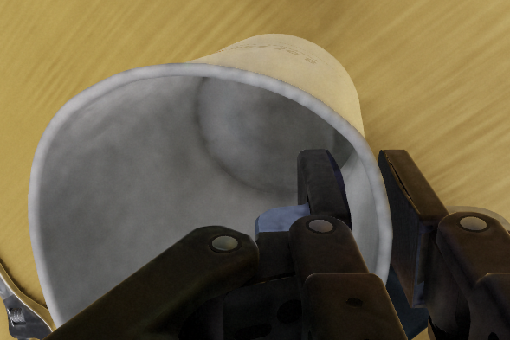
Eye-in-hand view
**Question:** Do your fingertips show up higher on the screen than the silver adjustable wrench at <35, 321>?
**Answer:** yes

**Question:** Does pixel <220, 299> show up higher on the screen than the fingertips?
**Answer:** no

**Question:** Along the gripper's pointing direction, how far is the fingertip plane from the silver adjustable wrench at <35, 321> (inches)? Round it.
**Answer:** approximately 8 in

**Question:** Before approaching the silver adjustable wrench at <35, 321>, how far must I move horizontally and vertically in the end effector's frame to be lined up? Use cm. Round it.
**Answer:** 15 cm to the left / 20 cm down

